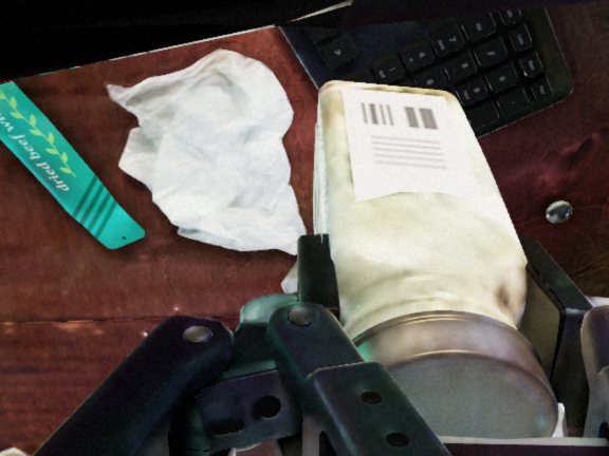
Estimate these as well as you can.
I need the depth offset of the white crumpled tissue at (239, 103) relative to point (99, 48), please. 42.9 cm.
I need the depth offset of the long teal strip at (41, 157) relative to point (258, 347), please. 33.2 cm.
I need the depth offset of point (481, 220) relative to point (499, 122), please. -29.5 cm.
